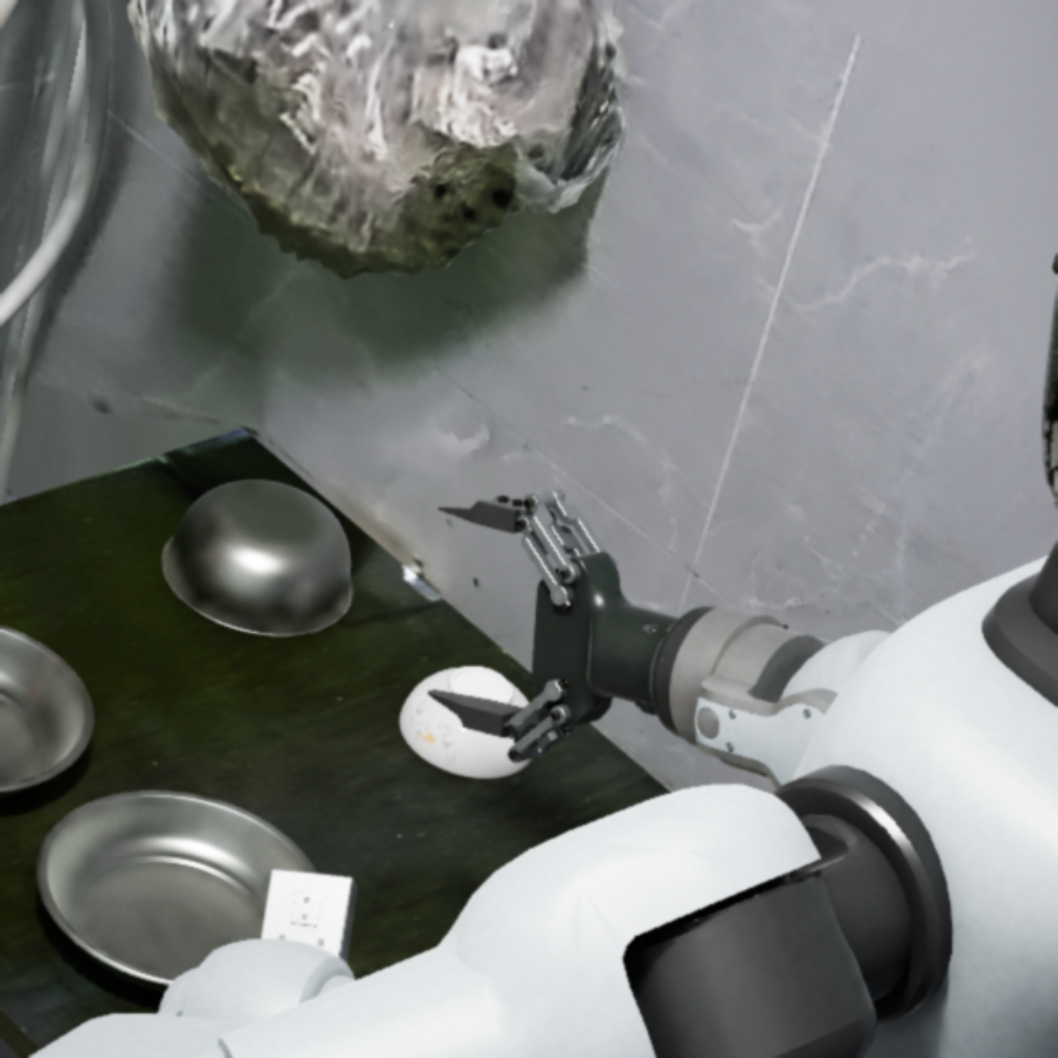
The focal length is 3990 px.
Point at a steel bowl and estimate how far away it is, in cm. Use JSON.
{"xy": [214, 557], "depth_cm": 251.0}
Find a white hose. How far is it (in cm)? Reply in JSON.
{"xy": [90, 166], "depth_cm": 269.2}
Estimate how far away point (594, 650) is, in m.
2.070
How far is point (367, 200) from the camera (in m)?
2.318
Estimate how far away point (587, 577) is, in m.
2.082
